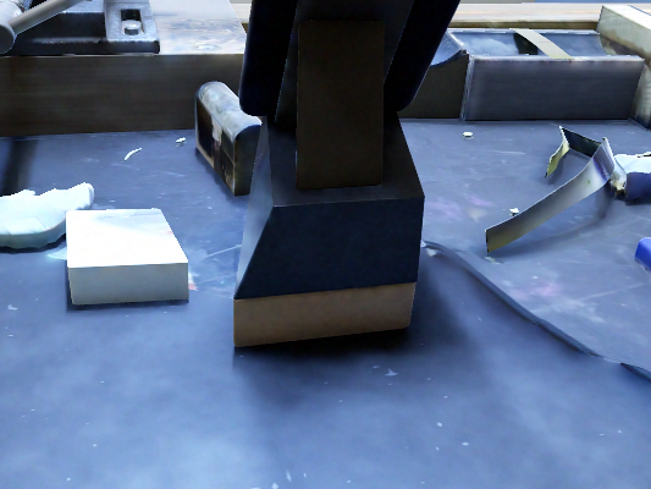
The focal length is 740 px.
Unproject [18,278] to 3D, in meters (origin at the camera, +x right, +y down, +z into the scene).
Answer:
(-0.119, 0.013, 0.284)

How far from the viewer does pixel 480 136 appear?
1.448ft

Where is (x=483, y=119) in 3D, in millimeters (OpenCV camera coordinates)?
(97, -77, 460)

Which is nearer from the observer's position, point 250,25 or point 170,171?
point 250,25

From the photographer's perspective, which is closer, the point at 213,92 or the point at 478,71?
the point at 213,92

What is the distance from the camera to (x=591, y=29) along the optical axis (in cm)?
53.3

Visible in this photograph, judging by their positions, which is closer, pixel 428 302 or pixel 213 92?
pixel 428 302

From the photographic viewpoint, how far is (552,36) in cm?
50.3

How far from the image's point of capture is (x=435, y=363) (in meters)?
0.257

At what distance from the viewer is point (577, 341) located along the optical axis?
0.896 ft

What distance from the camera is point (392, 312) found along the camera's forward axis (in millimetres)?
265

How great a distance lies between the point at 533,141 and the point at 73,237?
0.910 ft

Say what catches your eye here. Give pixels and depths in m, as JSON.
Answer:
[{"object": "bent strip", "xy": [580, 186], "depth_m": 0.339}, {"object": "phone stand", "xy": [332, 221], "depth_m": 0.239}, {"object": "crumpled tissue wad", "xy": [630, 171], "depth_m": 0.379}, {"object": "small white carton", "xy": [132, 261], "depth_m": 0.268}]

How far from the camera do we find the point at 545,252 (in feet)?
1.075

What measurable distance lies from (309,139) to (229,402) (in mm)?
88

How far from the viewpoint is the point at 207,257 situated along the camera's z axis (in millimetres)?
306

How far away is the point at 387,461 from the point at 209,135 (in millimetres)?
211

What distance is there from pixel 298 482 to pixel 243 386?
4.3cm
